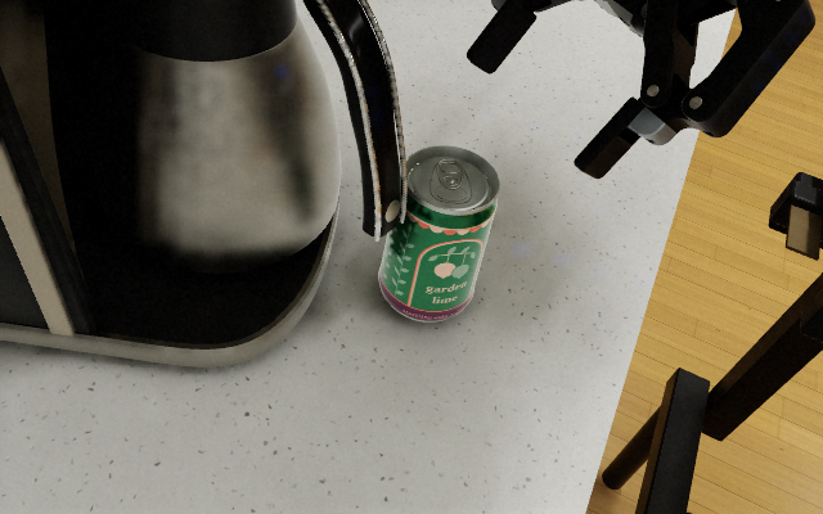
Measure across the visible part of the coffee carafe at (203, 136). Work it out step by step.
Real size: about 12.5 cm
Edges: (89, 136), (339, 136)
Size in pixels = 339 - 89 = 250 px
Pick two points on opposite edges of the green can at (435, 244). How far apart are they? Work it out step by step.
Real size: about 10.1 cm
Edges: (416, 320), (460, 148)
Size in pixels = sqrt((460 - 416)^2 + (320 - 148)^2) = 178 px
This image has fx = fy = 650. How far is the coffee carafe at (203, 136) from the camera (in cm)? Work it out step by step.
Depth = focal length * real size / size in pixels = 650 * 12.5 / 250 = 32.5 cm
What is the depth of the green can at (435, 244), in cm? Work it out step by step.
Depth = focal length * real size / size in pixels = 650 * 10.1 / 178 = 36.9 cm
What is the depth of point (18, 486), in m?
0.290
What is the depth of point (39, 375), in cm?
32.6
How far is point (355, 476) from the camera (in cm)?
31.4
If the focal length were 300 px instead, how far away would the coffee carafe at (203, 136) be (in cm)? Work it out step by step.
Depth = focal length * real size / size in pixels = 300 * 12.5 / 250 = 15.0 cm
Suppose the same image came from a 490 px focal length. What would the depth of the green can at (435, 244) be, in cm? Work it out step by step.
Depth = focal length * real size / size in pixels = 490 * 10.1 / 178 = 27.8 cm
